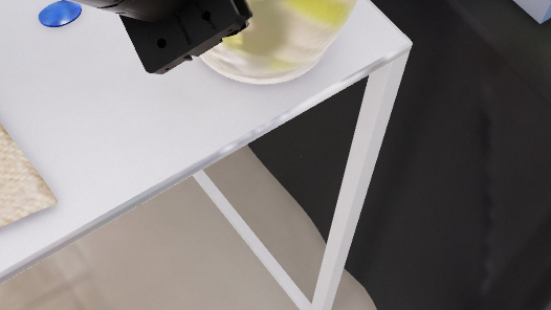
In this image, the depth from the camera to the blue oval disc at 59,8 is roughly 79.5 centimetres.
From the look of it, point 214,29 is 44.7 centimetres from the camera.
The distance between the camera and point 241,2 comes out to 46.9 centimetres.
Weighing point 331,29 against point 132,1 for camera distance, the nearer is point 132,1.
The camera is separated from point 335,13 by 67.8 centimetres.
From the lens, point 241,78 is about 75.3 centimetres away.
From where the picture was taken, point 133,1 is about 40.7 centimetres away.
